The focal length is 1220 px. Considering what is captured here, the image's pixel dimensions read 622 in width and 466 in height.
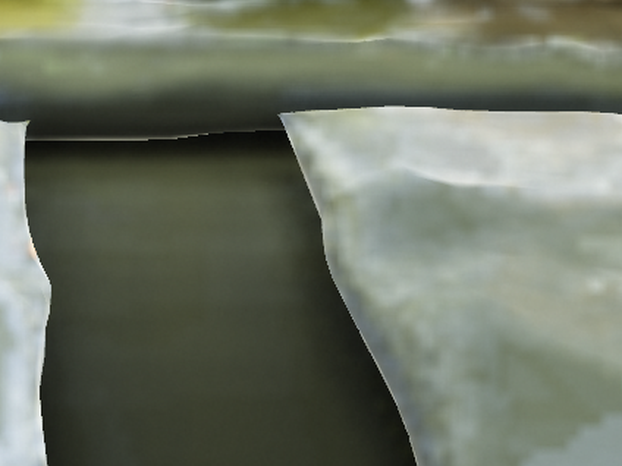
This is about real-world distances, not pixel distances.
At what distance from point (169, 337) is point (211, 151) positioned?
0.066m

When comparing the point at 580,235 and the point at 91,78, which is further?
the point at 91,78

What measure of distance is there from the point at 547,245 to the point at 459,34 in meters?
0.088

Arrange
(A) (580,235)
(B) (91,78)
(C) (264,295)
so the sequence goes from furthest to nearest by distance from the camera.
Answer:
(B) (91,78)
(C) (264,295)
(A) (580,235)

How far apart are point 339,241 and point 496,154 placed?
0.033 m

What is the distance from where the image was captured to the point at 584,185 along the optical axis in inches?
7.07

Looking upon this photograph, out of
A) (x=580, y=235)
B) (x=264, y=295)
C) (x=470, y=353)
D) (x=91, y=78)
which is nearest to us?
(x=470, y=353)

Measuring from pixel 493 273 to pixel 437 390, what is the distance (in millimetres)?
22

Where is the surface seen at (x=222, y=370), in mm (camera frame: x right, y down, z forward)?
(-12, 19, 170)

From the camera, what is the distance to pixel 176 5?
24.4 cm

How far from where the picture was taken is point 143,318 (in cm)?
18.0

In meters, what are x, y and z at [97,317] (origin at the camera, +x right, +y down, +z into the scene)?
(-0.031, 0.012, 0.179)

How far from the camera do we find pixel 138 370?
168 millimetres

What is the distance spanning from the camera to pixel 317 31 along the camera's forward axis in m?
0.235

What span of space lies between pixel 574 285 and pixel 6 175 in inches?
3.31

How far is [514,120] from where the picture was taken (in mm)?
213

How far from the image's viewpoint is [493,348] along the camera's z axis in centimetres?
14.0

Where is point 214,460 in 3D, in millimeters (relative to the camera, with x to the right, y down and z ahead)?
(-12, 28, 152)

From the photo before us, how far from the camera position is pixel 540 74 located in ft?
0.776

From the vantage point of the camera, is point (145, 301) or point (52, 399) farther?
point (145, 301)

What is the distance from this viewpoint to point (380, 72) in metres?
0.232

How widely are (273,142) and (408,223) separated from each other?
7.4 centimetres
